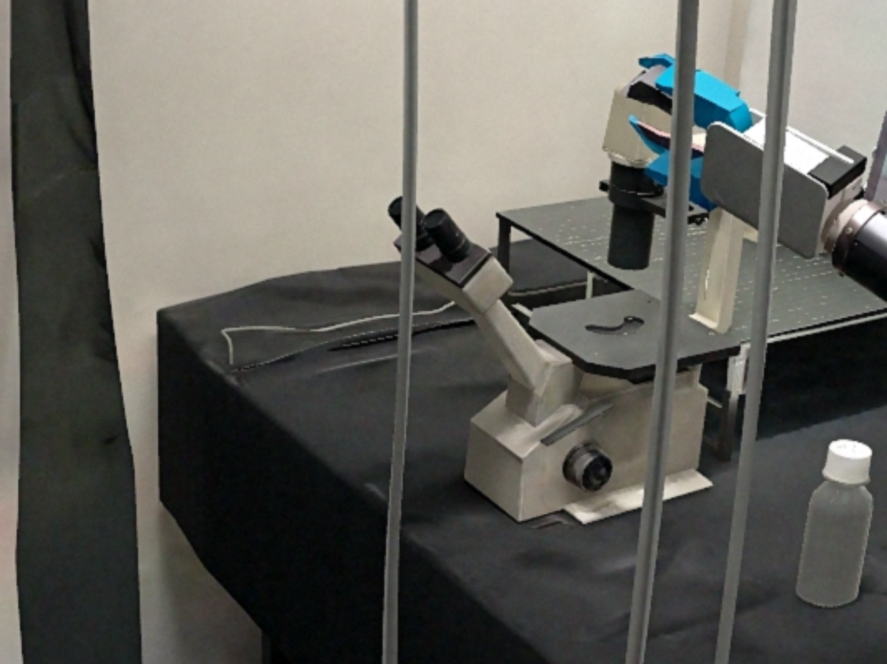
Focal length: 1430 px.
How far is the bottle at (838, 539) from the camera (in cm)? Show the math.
True size ~ 5.9 cm
Edges: (805, 533), (866, 544)
Apparent size = sqrt((866 - 805)**2 + (544 - 533)**2) = 62 px
Depth = focal length * true size / apparent size = 1430 * 5.9 / 62 = 136.1 cm
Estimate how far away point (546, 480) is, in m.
1.492
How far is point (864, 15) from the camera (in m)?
1.757
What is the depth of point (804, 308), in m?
1.713
